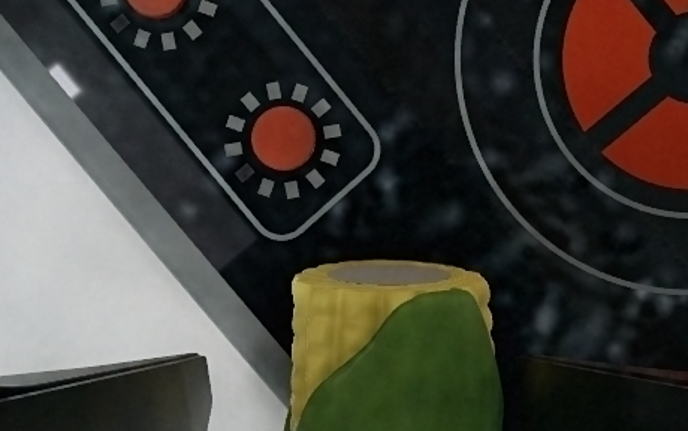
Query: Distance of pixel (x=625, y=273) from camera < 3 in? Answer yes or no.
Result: no
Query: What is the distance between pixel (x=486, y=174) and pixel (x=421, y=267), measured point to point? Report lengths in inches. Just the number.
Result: 1.0
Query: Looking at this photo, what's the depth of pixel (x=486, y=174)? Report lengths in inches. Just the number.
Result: 5.2
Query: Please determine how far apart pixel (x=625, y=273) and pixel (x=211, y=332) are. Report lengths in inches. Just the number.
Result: 3.1
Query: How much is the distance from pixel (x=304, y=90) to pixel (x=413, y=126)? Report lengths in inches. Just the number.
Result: 0.8
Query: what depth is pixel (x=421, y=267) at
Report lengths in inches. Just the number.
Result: 4.7
